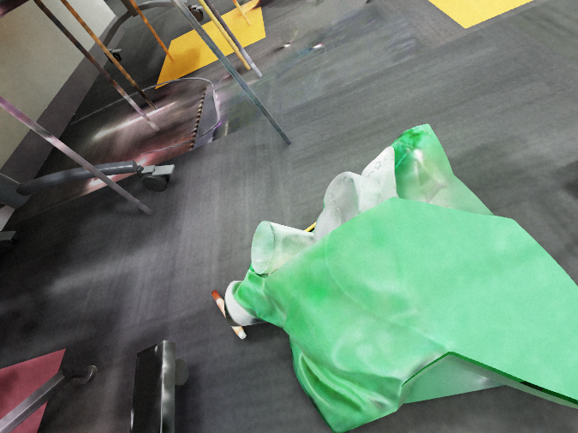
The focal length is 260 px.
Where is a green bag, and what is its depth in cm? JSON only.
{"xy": [355, 336], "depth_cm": 27.6}
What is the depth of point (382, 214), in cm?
33.5
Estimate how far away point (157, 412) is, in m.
0.381
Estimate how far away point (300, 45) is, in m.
1.045
